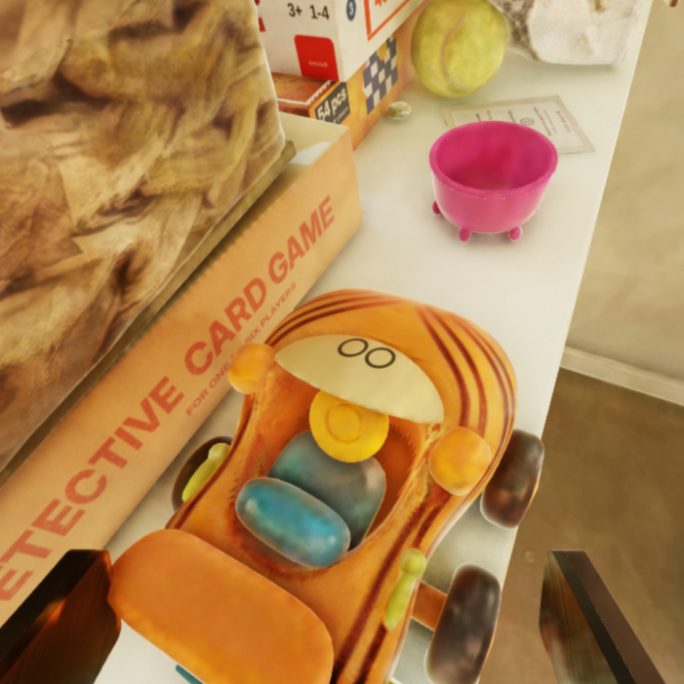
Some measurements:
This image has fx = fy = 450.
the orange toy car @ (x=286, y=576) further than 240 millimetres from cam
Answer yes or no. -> no
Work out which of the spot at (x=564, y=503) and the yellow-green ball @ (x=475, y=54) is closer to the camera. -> yellow-green ball @ (x=475, y=54)
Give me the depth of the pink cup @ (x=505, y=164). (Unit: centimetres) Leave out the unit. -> 22
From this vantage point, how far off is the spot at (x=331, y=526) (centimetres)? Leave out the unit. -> 10
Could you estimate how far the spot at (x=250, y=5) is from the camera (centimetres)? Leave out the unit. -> 12
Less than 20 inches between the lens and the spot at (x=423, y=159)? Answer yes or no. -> yes
